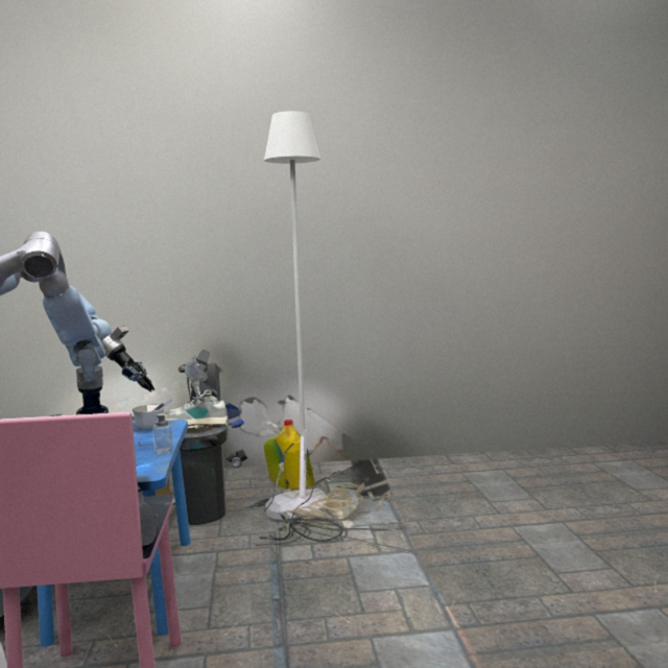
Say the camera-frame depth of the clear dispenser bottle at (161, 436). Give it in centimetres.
Roughly 200 cm.
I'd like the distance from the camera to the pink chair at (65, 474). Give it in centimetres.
I'd estimate 134 cm.
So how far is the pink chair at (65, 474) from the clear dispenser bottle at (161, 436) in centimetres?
It comes to 66 cm.
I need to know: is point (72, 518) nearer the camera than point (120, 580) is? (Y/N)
Y
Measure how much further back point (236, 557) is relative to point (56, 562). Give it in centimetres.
94 cm.
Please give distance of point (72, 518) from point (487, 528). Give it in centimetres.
They're about 164 cm apart.
